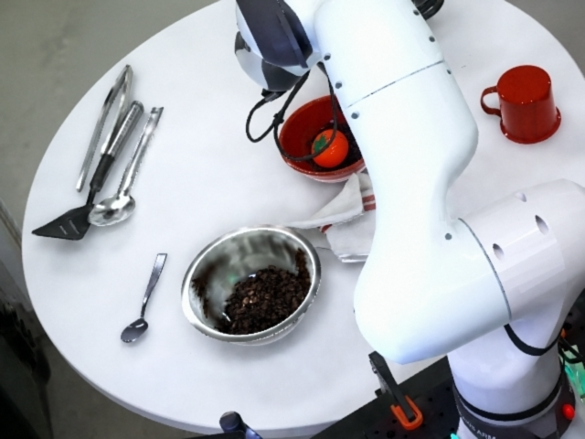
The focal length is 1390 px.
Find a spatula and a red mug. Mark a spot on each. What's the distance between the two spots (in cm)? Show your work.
Spatula: at (137, 107), depth ≈ 229.3 cm
Red mug: at (518, 112), depth ≈ 202.6 cm
Offset across the image ≈ 58.5 cm
Depth offset = 229.3 - 202.6 = 26.7 cm
Distance = √(offset across the image² + depth offset²) = √(58.5² + 26.7²) = 64.3 cm
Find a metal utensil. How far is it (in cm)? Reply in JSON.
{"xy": [111, 205], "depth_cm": 219.4}
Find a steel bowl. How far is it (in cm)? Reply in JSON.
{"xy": [246, 255], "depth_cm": 201.3}
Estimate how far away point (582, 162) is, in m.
2.021
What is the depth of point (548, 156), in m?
2.043
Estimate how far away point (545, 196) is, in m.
1.296
